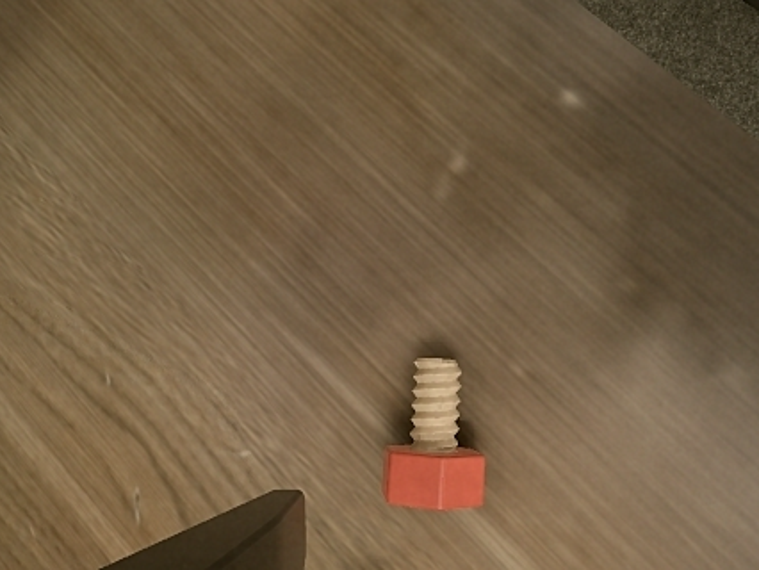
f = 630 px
Prompt: Along the approach axis, how far is the red screw ahead of the jaws? Report lengths in cm. Number only.
Response: 5.9

Prompt: Based on this wrist cam shot, is the red screw left of where the TCP is now?
Response: Yes

Prompt: Could you tell me how far to the left or right the spot at pixel <326, 453> is from the fingers? Report lengths in cm. Number only. Positive means right.
Response: -4.8

Prompt: Under 10 centimeters from my fingertips to the spot at pixel <56, 65>?
Response: No

Prompt: What is the forward (approach-axis) distance from the jaw tips to the spot at pixel <326, 453>? Report lengths in cm. Number only.
Response: 9.6

